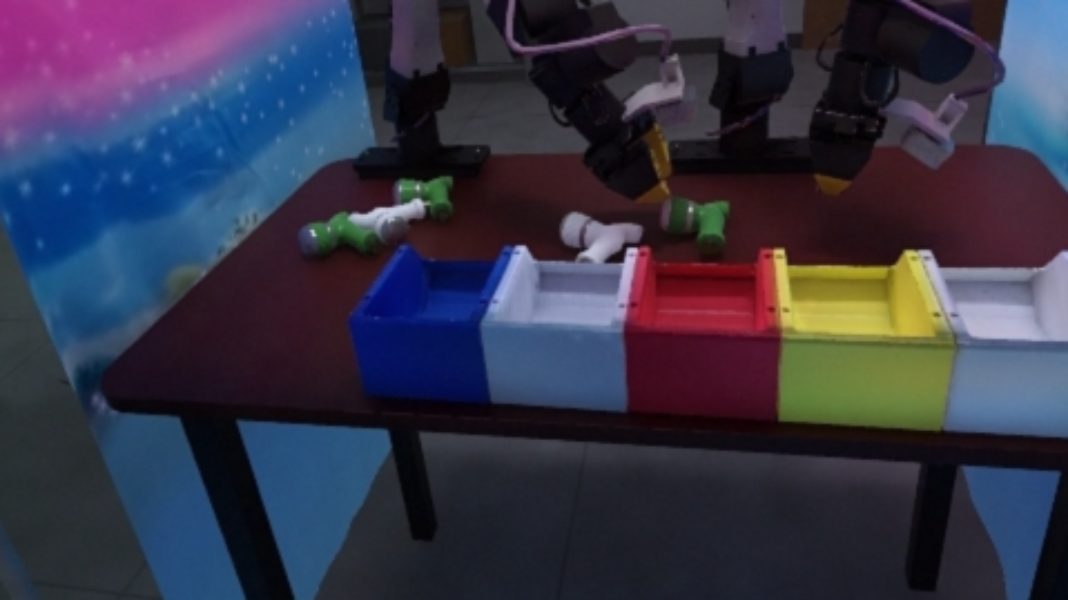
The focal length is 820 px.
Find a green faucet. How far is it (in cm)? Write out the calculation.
Pixel: (694, 215)
Edges: (660, 223), (722, 229)
Size in the image = sqrt((722 - 660)^2 + (229 - 223)^2) = 62 px
Physical size: about 7.1 cm
Depth = focal length * physical size / size in the image = 820 * 7.1 / 62 = 93.9 cm
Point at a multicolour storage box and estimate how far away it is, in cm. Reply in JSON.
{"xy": [678, 346], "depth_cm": 64.7}
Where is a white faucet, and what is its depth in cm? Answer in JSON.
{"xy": [393, 226], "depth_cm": 99.5}
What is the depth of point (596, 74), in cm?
81.9
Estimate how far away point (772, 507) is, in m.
1.520
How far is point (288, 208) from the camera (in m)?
1.157
